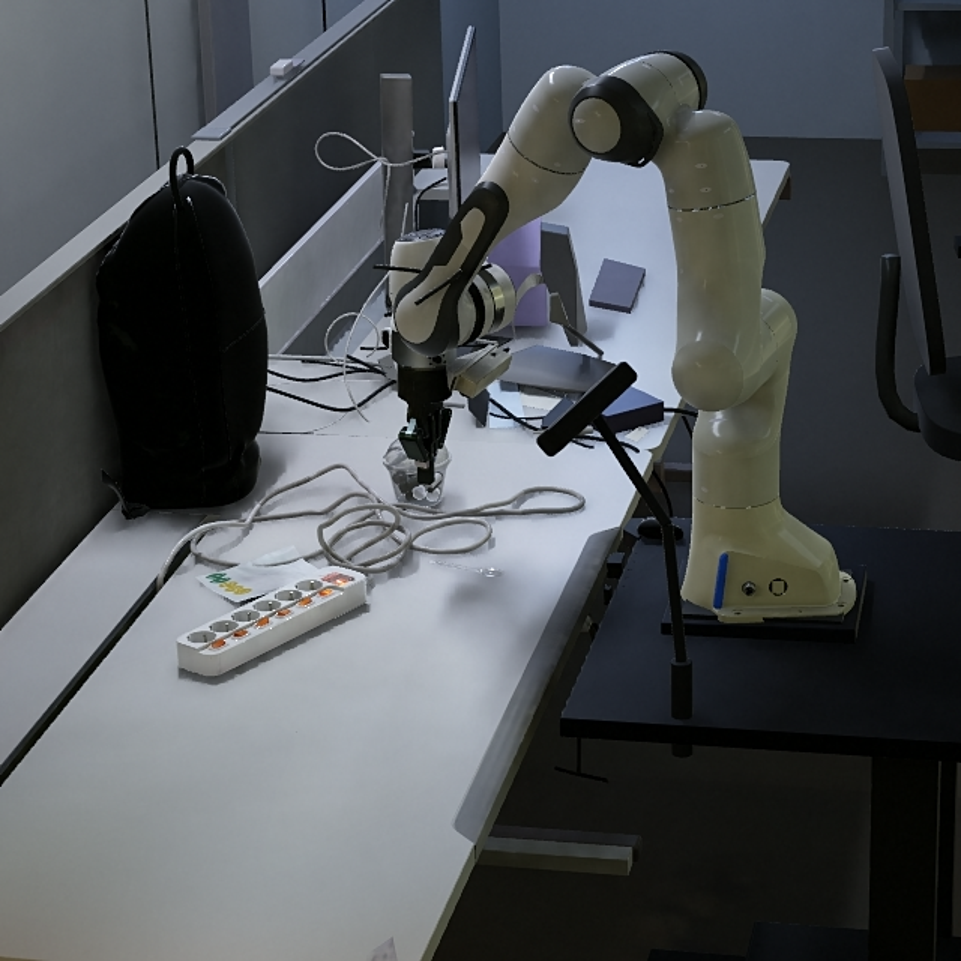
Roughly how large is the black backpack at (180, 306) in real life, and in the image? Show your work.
Actual span ~ 53.0 cm
Edges: (176, 148), (187, 508)
Span in the image = sqrt((187 - 176)**2 + (508 - 148)**2) = 360 px
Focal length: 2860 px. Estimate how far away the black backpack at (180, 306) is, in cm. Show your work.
Distance = focal length * actual span / span in the image = 2860 * 53.0 / 360 = 421.1 cm
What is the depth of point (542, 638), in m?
3.751
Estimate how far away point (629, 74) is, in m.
3.470
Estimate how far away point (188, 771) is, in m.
3.419
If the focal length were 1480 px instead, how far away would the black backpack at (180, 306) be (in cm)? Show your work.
Distance = focal length * actual span / span in the image = 1480 * 53.0 / 360 = 217.9 cm
